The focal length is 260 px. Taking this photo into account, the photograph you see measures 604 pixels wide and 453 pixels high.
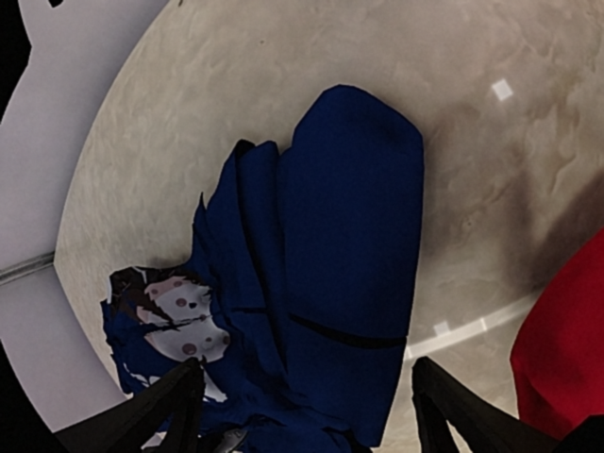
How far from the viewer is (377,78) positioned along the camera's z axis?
110mm

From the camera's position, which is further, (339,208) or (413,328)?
(413,328)

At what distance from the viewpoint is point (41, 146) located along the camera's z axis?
0.703 ft

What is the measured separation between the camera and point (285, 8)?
0.116m

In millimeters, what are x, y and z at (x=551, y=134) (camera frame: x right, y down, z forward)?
(122, -45, 81)

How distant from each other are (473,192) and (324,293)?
0.085 metres

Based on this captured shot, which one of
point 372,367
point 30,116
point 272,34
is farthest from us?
point 30,116

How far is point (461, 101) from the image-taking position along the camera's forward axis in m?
0.098

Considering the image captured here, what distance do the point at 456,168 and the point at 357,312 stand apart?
0.082m

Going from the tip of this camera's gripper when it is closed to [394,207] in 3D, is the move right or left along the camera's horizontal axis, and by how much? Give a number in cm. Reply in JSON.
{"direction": "right", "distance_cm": 2.9}

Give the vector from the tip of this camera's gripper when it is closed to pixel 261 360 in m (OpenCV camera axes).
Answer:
(-0.024, 0.014, 0.036)

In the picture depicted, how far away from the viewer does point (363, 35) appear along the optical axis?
4.18 inches

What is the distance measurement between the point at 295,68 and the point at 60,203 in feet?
1.680

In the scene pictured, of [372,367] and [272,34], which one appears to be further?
[272,34]

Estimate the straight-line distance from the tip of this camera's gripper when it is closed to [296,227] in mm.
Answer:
59

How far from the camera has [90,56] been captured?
0.556 feet

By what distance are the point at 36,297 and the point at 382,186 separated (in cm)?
78.2

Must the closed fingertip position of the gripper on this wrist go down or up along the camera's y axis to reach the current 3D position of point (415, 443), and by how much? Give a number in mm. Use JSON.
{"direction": "down", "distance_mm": 123}

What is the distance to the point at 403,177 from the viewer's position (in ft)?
0.281

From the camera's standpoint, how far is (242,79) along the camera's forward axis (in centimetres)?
13.8

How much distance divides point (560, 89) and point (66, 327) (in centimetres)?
87.4

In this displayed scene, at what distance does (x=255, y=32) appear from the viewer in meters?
0.127

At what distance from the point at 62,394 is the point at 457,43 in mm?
847

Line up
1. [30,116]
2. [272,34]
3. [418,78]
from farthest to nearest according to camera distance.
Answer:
1. [30,116]
2. [272,34]
3. [418,78]

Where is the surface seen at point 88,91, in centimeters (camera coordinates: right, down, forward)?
(-25.5, -16.2, 20.9)

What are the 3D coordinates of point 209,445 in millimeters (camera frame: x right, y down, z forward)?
(-69, 162, 137)

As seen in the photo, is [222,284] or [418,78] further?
[222,284]
